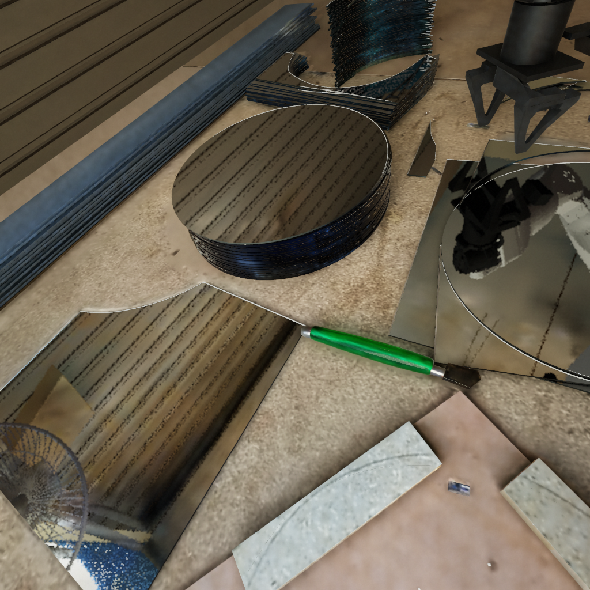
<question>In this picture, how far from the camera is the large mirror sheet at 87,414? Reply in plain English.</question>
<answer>Roughly 40.0 cm.</answer>
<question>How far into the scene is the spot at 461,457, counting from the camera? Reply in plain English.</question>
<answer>The spot at 461,457 sits about 29.7 cm away.</answer>
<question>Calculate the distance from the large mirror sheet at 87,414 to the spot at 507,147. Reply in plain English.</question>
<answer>Best guess: 65.5 cm.</answer>
